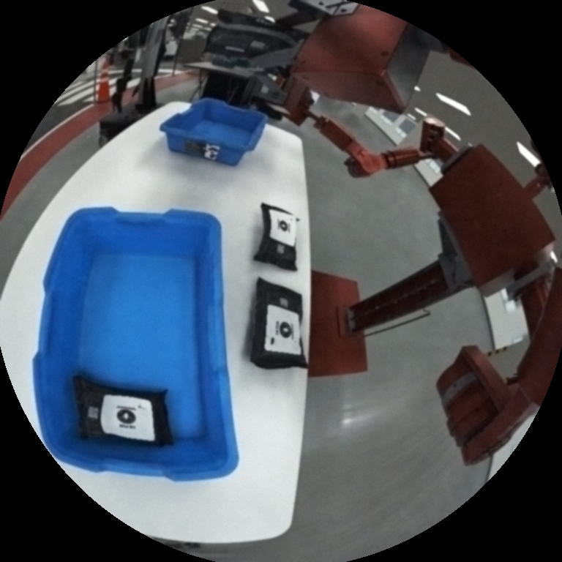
Question: Is point x=337, y=241 less than 300 centimetres from the camera?
Answer: yes

Question: Which is at less depth: the empty blue bin near x=186, y=135 or the black packet near x=91, y=396? Reply in plain English.
Answer: The closer one is the black packet.

Question: Who's farther from the camera here, point x=235, y=174 or point x=101, y=324? Reply in plain English.
Answer: Point x=235, y=174, it's more distant.

Question: Range to point x=285, y=212? Reply in plain English.
Answer: Close to 36.5 centimetres.

Question: Can you tell how far point x=166, y=326 is from the camera? Reply in plain English.
Answer: Its depth is about 23.6 centimetres.

Question: Of point x=323, y=458 and point x=385, y=373, which sits deeper in the scene? Reply in plain English.
Answer: Point x=385, y=373 is the farther one.

Question: Please give distance of the empty blue bin near x=186, y=135 from the black packet near x=91, y=396. Reply in plain English.
Answer: Just about 48.8 centimetres.

